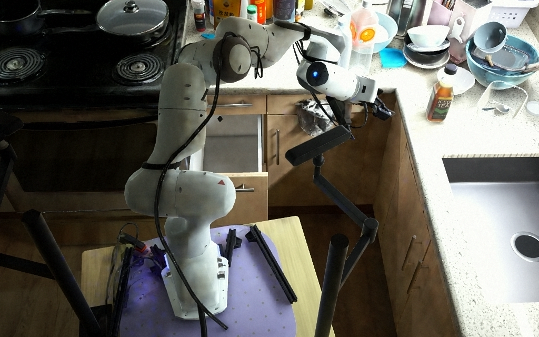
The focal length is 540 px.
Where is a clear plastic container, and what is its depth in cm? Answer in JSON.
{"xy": [490, 118], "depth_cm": 178.0}
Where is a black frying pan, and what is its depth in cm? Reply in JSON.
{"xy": [121, 41], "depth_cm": 198.0}
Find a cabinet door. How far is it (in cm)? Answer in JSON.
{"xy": [408, 243], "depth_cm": 193.6}
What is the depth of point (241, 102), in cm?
206.4
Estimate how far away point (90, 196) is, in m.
2.258
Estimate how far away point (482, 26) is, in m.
1.957
